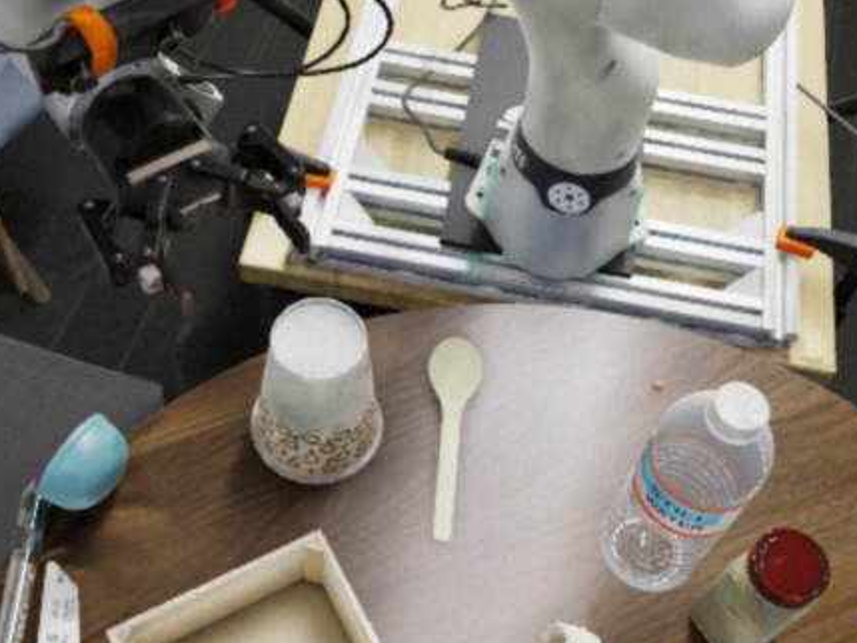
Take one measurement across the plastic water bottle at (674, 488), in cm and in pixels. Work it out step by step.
Physical span ≈ 6.1 cm
Edge pixels: (635, 463), (729, 525)
Span in the image = √((729 - 635)² + (525 - 463)²) = 113 px
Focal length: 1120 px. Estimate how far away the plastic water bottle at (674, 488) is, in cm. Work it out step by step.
Distance from the camera = focal length · physical span / span in the image = 1120 · 6.1 / 113 = 60.5 cm
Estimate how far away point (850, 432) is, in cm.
79.3
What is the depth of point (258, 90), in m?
2.315
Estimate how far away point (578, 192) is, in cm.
101.7
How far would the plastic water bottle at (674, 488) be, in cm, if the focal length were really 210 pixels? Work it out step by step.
Distance from the camera = focal length · physical span / span in the image = 210 · 6.1 / 113 = 11.3 cm
